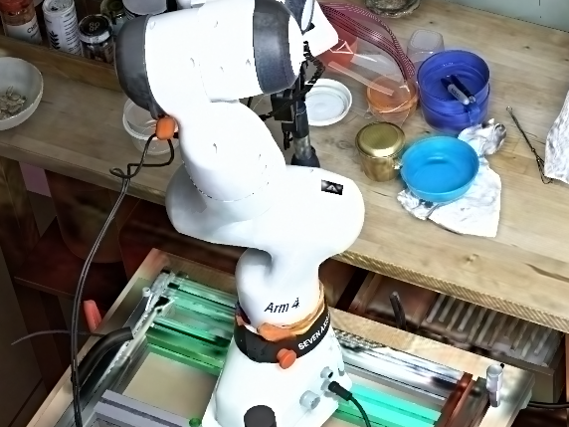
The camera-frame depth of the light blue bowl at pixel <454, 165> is 323 centimetres.
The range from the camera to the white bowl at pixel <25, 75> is 342 centimetres.
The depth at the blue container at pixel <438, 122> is 326 centimetres.
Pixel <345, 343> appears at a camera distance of 305 centimetres.
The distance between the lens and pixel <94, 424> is 302 centimetres.
